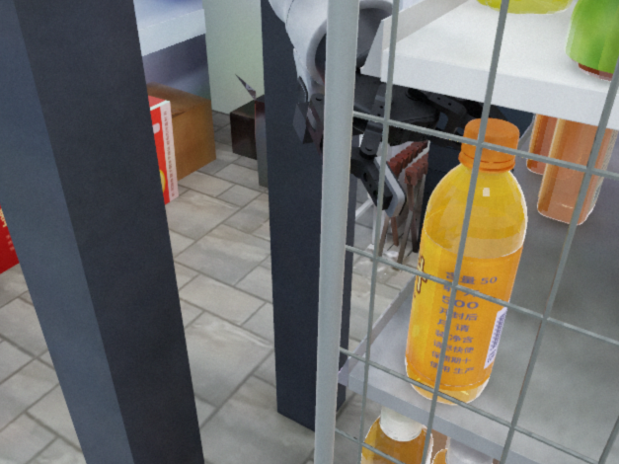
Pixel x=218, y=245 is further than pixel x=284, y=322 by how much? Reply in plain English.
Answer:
Just about 0.88 metres.
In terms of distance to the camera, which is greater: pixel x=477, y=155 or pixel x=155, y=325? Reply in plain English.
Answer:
Pixel x=155, y=325 sits farther back.
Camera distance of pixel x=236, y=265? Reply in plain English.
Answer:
Approximately 2.24 metres.
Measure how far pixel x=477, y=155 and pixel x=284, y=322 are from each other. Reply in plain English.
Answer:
Roughly 1.20 metres.
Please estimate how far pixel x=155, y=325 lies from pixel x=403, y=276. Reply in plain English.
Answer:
Estimated: 1.45 metres.
